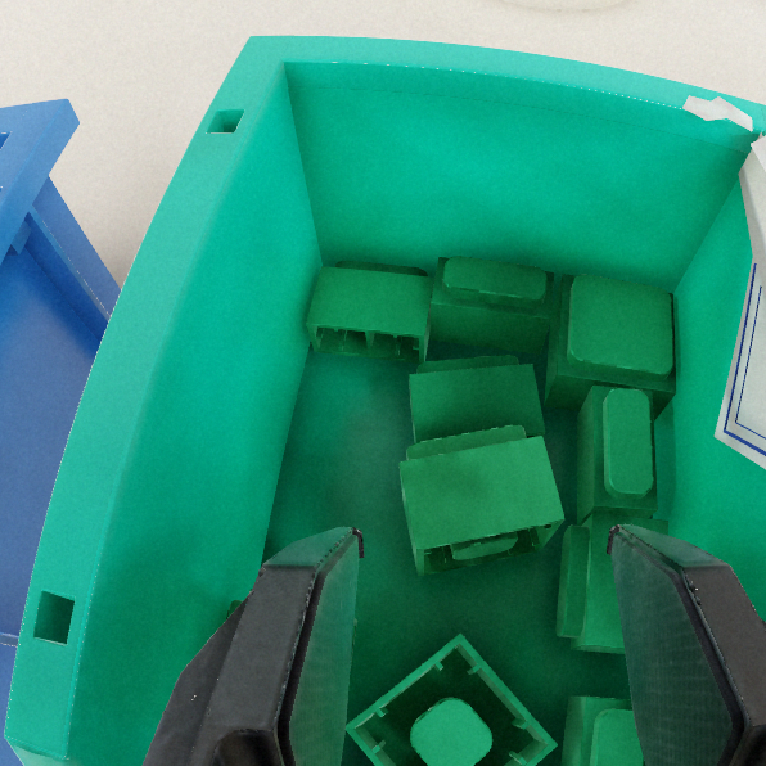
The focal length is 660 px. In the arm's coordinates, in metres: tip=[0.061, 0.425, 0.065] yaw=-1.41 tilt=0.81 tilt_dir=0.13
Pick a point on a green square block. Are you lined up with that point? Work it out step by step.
Green square block: pixel (473, 492)
Spot straight below the gripper: (461, 602)
Gap right in the image ≈ 0.001 m
Gap up in the image ≈ 0.018 m
Image right, in the arm's axes = (cos(yaw), sin(yaw)) = (cos(-1.41), sin(-1.41)) = (0.160, -0.987)
Image up, in the arm's axes = (-sin(yaw), cos(yaw)) = (0.987, 0.160)
Move = gap right × image right + gap up × image up = 0.001 × (0.160, -0.987) + 0.018 × (0.987, 0.160) = (0.018, 0.002) m
New position = tip + move = (0.061, 0.425) + (0.018, 0.002) = (0.079, 0.427) m
Distance to move = √(0.018² + 0.002²) = 0.018 m
Lined up (within 0.02 m)? 0.018 < 0.02, so yes
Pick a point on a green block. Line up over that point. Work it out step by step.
Green block: pixel (370, 328)
Spot straight below the gripper: (461, 602)
Gap right in the image ≈ -0.024 m
Gap up in the image ≈ 0.066 m
Image right, in the arm's axes = (cos(yaw), sin(yaw)) = (cos(-1.41), sin(-1.41)) = (0.160, -0.987)
Image up, in the arm's axes = (-sin(yaw), cos(yaw)) = (0.987, 0.160)
Move = gap right × image right + gap up × image up = -0.024 × (0.160, -0.987) + 0.066 × (0.987, 0.160) = (0.061, 0.034) m
New position = tip + move = (0.061, 0.425) + (0.061, 0.034) = (0.122, 0.459) m
Distance to move = √(0.061² + 0.034²) = 0.070 m
Lined up before the move (within 0.02 m)? 0.070 ≥ 0.02, so no
